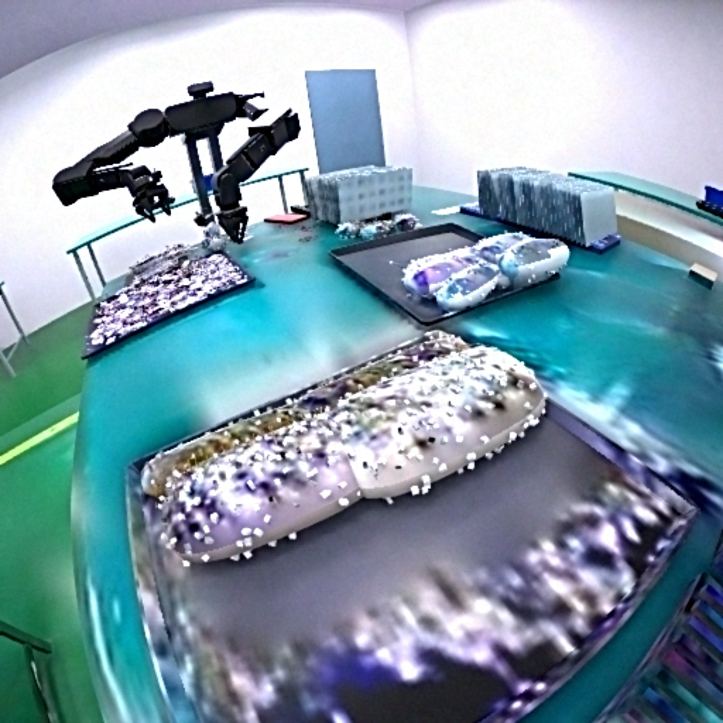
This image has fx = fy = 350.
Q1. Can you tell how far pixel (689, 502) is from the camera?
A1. 20.2 cm

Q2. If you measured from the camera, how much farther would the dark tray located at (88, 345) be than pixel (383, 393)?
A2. 24.1 cm

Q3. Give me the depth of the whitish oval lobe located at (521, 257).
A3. 50.3 cm

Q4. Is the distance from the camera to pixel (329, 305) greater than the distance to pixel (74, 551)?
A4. yes

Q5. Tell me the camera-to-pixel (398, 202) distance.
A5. 98.3 cm

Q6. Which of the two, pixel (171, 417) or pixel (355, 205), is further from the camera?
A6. pixel (355, 205)

